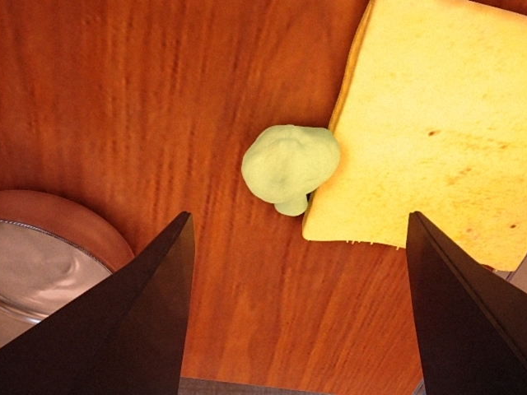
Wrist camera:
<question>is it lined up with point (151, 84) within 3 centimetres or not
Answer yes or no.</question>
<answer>no</answer>
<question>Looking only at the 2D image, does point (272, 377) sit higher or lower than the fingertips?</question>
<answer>lower</answer>
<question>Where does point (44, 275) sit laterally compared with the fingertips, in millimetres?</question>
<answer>left: 123</answer>
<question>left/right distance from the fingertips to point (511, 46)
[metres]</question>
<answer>right: 0.071</answer>
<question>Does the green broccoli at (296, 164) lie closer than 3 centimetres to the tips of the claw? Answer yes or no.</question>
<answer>no</answer>
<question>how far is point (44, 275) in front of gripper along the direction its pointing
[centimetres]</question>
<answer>8.2</answer>
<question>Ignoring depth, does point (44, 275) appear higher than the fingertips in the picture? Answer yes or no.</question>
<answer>no</answer>
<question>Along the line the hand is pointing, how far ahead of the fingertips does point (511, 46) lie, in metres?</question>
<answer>0.050</answer>
